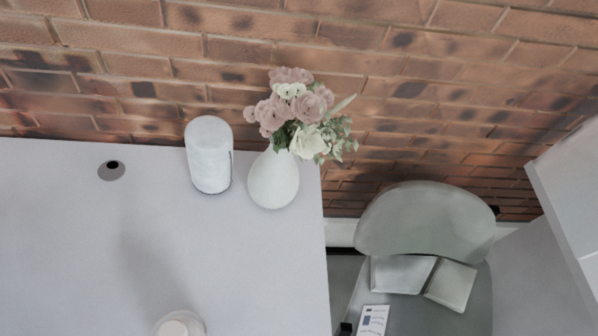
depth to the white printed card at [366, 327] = 98.7 cm
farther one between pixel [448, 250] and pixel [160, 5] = pixel [448, 250]
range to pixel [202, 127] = 67.8 cm
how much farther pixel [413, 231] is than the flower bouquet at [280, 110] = 40.1 cm
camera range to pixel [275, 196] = 74.6 cm
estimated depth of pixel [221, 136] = 67.5 cm
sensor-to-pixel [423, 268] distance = 106.7 cm
